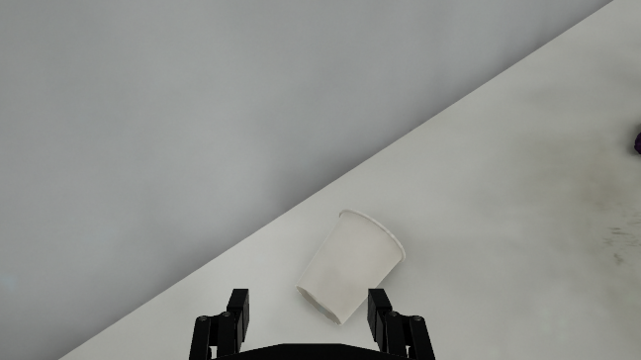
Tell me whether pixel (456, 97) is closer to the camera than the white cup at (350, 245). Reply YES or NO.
NO

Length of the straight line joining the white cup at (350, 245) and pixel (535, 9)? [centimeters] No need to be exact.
I'd say 50 centimeters.

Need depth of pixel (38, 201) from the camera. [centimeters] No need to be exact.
The depth is 31 centimeters.

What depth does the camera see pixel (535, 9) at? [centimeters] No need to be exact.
Somewhere near 59 centimeters.

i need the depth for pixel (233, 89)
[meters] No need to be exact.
Depth: 0.37 meters.

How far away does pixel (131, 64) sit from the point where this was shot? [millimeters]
I'd say 303 millimeters.

